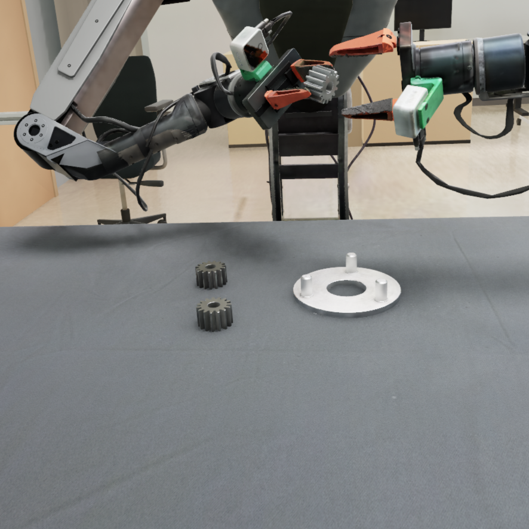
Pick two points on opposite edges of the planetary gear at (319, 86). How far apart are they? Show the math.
True size ≈ 4.2 cm
Edge pixels: (315, 100), (326, 67)
Apparent size = √((326 − 315)² + (100 − 67)²) = 35 px
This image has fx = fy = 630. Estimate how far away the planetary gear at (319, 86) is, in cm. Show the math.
Distance = focal length × true size ÷ apparent size = 630 × 4.2 ÷ 35 = 75.6 cm
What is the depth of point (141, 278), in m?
0.901
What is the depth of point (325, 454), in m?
0.528
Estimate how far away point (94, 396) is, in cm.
63.0
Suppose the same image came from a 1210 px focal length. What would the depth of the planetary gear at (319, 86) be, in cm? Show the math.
Distance = focal length × true size ÷ apparent size = 1210 × 4.2 ÷ 35 = 145.2 cm
